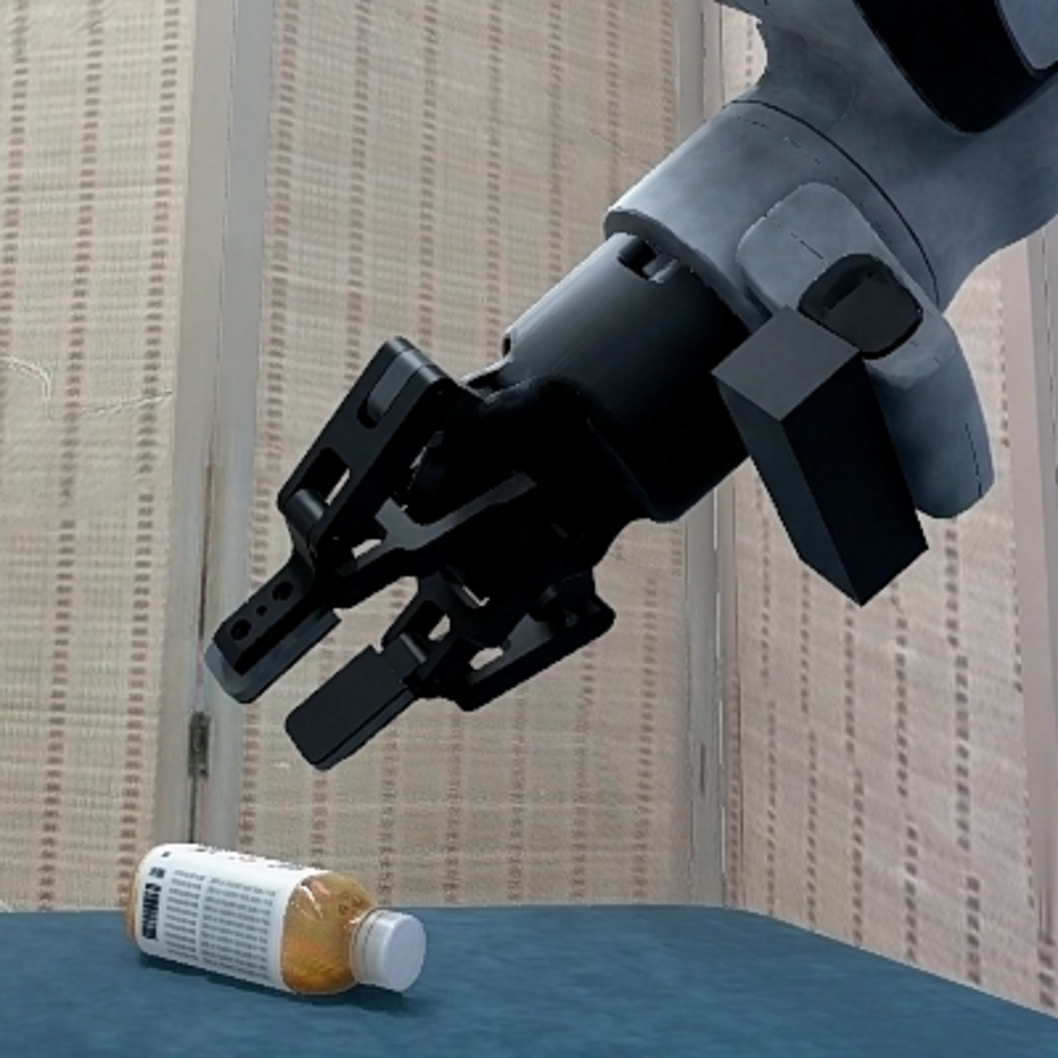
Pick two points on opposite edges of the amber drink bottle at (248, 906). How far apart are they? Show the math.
True span ≈ 6.4 cm
Edge pixels: (232, 975), (261, 857)
Apparent span = √((261 - 232)² + (975 - 857)²) = 122 px
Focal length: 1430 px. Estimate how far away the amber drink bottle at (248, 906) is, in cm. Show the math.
Distance from the camera = focal length · true span / apparent span = 1430 · 6.4 / 122 = 75.0 cm
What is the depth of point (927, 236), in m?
0.381
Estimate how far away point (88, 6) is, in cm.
116.4
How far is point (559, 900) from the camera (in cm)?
119.5
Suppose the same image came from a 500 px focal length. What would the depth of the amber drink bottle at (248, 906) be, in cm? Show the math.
Distance from the camera = focal length · true span / apparent span = 500 · 6.4 / 122 = 26.2 cm
